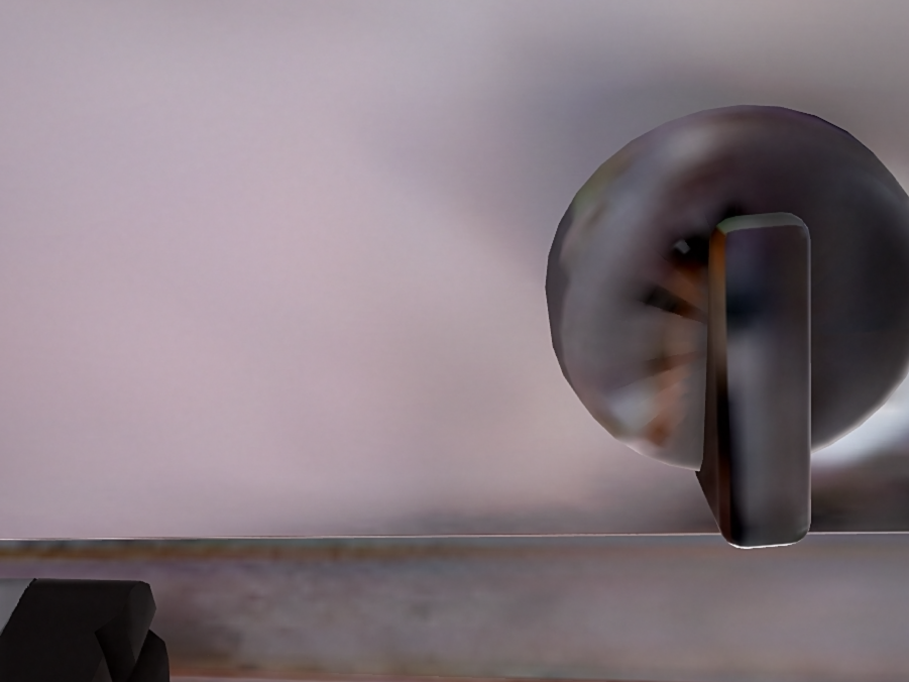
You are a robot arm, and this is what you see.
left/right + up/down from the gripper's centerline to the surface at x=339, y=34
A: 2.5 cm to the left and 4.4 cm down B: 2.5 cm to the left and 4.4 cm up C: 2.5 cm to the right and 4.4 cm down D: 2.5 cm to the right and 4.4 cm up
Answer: B
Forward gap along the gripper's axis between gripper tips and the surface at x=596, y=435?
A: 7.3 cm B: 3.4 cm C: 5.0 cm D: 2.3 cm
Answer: C
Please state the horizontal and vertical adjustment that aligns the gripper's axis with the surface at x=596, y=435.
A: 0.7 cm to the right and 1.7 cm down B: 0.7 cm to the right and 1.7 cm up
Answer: A
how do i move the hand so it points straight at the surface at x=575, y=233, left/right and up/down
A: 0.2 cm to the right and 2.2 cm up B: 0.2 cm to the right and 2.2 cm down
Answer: A
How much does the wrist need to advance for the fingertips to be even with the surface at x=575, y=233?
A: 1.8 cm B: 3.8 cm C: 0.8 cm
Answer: B
